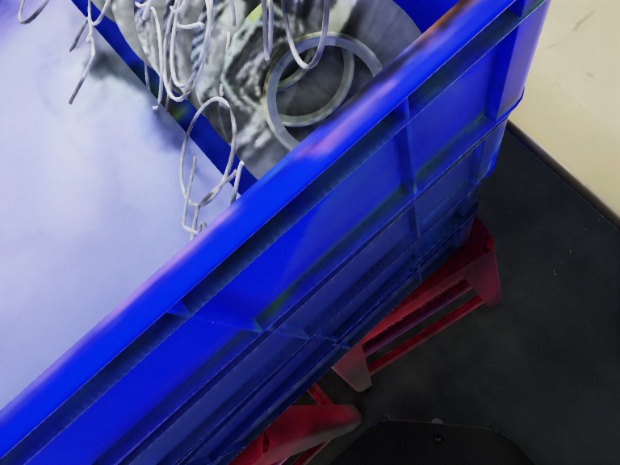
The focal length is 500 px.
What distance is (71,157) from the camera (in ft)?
1.171

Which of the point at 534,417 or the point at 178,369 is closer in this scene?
the point at 178,369

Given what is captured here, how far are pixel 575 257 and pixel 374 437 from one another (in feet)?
1.917

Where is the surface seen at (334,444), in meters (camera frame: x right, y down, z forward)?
(0.050, 0.429, 1.014)

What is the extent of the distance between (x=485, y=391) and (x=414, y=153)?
84.2cm

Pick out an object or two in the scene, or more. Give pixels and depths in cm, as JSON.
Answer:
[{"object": "bent wires", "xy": [209, 6], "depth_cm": 25.3}]

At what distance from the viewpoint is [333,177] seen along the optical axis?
8.04 inches

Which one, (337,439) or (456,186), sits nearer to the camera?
(456,186)

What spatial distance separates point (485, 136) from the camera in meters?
0.314

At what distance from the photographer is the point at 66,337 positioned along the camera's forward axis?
0.316m

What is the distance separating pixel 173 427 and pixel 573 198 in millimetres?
951

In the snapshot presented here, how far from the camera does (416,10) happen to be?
308mm

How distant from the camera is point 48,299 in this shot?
0.327 metres

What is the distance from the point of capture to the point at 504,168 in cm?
107.8

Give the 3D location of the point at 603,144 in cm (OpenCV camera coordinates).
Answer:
(20.1, -6.0, 34.3)

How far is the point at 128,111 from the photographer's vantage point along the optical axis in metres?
0.356

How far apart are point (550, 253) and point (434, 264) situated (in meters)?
0.513

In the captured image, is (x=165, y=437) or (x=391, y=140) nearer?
(x=391, y=140)
